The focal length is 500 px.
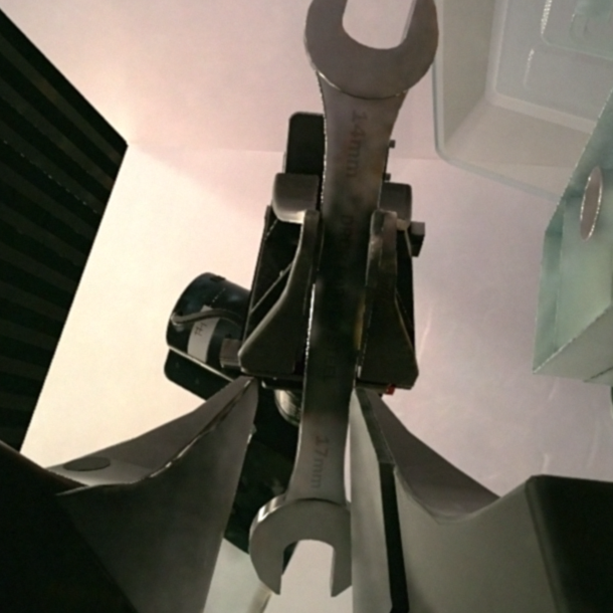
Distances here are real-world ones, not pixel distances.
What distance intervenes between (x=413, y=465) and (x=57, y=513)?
59 millimetres

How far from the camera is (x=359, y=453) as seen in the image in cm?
12.0

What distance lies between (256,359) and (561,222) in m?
0.459

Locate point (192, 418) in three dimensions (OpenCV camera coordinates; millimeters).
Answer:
(-23, 23, 104)

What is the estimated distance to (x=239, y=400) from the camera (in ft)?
0.406

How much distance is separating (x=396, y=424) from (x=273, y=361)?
0.268 feet

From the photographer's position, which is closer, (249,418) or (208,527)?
(208,527)

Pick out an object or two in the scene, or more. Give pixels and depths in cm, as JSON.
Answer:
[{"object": "silver wrench", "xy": [317, 497], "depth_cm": 15.9}]

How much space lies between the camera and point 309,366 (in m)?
0.148

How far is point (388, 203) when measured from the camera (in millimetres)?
223

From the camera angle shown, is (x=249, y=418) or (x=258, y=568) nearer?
(x=249, y=418)

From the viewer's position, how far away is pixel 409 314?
206 millimetres

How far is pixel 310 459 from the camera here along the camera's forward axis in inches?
6.12

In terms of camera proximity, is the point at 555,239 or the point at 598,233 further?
the point at 555,239

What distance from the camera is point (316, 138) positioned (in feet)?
0.867

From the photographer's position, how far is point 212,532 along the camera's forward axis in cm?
11.4

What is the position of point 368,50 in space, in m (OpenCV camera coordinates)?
(0.016, -0.065, 0.125)

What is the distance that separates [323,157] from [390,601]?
0.229 meters
